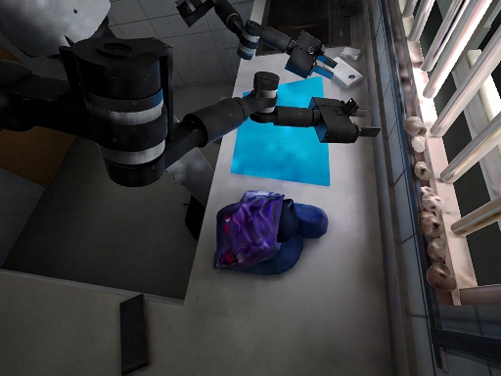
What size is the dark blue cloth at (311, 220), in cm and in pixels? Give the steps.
True size ≈ 9.2 cm
Opposite edges: (311, 204), (311, 238)
Size in the image = 238 - 204 = 34 px
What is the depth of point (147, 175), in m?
0.309
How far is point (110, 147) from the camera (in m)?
0.259
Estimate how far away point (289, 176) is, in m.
0.757
